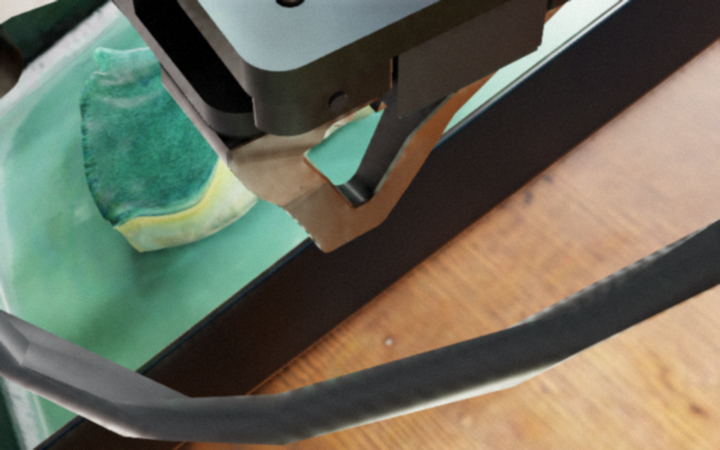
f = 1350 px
Measured from the camera, pixel (x=437, y=206) is 0.34 m away.
Measured in 3D, the distance from pixel (x=400, y=351) to pixel (x=437, y=206) is 0.04 m.
Seen from the camera, pixel (x=580, y=332) lies at a depth of 0.11 m.
The picture puts pixel (x=57, y=260) at a depth of 0.42 m.
The camera is separated from pixel (x=400, y=351) by 0.35 m.
